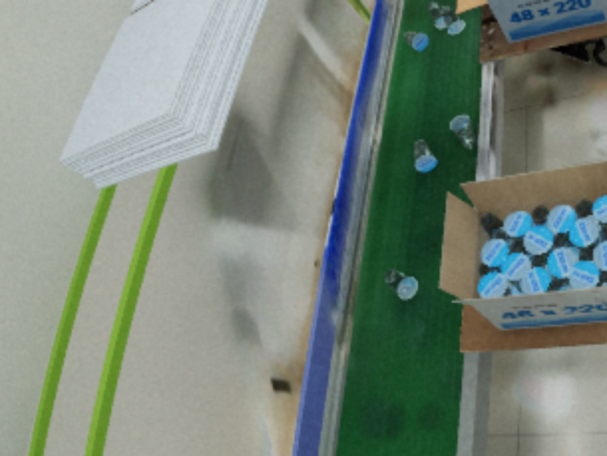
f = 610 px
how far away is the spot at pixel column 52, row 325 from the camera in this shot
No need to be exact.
1.6 m
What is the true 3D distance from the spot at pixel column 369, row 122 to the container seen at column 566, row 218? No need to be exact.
0.9 m
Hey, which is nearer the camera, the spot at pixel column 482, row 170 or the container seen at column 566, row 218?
the container seen at column 566, row 218
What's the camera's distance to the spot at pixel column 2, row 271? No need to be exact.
1.5 m
